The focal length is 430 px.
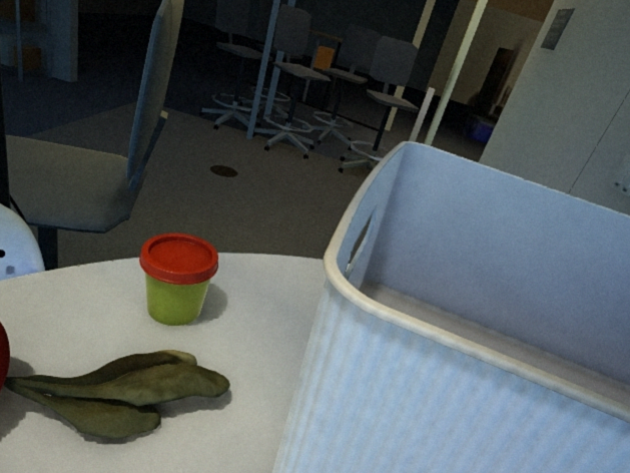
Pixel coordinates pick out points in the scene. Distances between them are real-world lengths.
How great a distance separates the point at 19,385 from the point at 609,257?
453mm

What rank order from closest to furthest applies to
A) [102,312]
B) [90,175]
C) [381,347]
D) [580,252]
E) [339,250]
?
[381,347], [339,250], [102,312], [580,252], [90,175]

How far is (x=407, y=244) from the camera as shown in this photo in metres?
0.435

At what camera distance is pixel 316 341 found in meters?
0.175

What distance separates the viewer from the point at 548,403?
0.464 feet

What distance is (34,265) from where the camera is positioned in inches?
15.82

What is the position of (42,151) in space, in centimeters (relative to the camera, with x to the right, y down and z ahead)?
(-75.4, -23.4, 118.7)

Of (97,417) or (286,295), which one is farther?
(286,295)

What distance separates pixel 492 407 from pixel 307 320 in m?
0.248

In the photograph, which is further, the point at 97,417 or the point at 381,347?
the point at 97,417

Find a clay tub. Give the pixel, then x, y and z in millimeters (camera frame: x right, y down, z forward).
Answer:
(177, 313), at (-105, 59, 327)

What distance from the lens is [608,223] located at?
37.5 centimetres

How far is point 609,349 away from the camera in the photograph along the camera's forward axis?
0.412m

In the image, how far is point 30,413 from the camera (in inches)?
9.69

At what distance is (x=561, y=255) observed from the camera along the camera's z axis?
39.5 cm

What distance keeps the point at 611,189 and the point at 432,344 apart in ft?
4.928

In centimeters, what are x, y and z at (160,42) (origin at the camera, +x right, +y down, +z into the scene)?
(-30.4, -38.2, 84.7)

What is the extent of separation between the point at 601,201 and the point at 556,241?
3.971 feet
